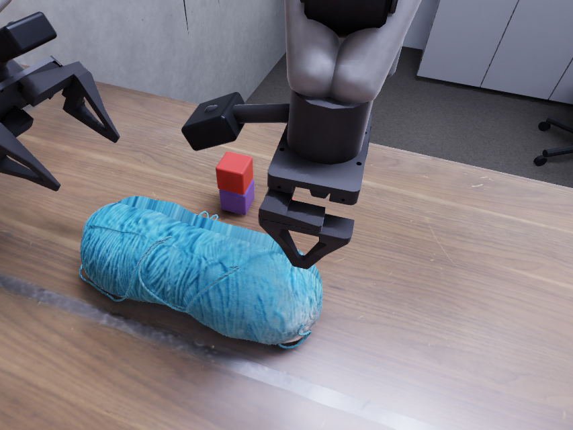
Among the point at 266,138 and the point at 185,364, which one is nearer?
the point at 185,364

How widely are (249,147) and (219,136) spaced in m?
0.423

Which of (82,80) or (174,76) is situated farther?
(174,76)

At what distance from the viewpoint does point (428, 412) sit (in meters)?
0.419

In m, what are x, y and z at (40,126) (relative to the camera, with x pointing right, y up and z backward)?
(-0.467, 0.168, -0.727)

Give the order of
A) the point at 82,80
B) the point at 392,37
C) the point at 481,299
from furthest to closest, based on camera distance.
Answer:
1. the point at 481,299
2. the point at 82,80
3. the point at 392,37

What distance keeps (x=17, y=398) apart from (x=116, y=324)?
0.118 meters

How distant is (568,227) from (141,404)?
64.0 centimetres

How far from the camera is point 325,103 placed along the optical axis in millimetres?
254

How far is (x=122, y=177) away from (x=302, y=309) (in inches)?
15.81

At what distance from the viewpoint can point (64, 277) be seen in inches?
19.86

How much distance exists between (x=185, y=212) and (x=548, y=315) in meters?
0.473

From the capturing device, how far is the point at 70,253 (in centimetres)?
53.1

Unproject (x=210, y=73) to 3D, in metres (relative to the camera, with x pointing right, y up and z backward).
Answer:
(-0.371, 0.689, -1.906)

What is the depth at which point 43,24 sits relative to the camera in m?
0.331

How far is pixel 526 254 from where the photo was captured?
574mm

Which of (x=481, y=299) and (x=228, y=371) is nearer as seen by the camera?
(x=228, y=371)

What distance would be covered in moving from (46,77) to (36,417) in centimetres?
34.8

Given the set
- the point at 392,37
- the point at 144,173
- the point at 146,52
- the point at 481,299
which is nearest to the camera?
the point at 392,37

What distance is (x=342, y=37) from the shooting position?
0.258 metres

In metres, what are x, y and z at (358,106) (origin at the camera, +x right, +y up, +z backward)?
(0.046, 0.069, -0.254)

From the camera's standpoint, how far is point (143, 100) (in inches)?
31.67

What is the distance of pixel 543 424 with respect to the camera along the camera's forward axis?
419 millimetres
